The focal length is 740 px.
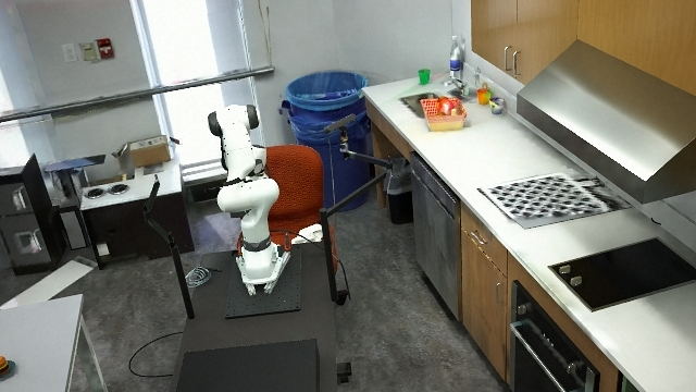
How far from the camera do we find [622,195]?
3.21 metres

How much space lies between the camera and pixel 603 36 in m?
2.52

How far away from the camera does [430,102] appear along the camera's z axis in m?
4.14

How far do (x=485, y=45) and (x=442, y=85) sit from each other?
114.2 cm

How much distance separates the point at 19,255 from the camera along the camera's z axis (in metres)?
4.68

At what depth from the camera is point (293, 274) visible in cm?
314.7

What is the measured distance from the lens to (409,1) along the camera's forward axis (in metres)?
4.68

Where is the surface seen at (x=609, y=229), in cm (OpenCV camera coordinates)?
(106.7, 13.5, 302.0)

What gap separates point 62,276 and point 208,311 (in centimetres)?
209.9

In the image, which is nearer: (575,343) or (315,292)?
(575,343)

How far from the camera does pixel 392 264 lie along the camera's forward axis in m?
4.48

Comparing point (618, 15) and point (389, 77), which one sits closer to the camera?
point (618, 15)

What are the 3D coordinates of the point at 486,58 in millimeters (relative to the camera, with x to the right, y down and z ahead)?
(644, -639, 3439)

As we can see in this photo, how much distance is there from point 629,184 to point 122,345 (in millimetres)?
2923

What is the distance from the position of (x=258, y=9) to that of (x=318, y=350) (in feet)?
9.35

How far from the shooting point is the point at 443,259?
3795 millimetres
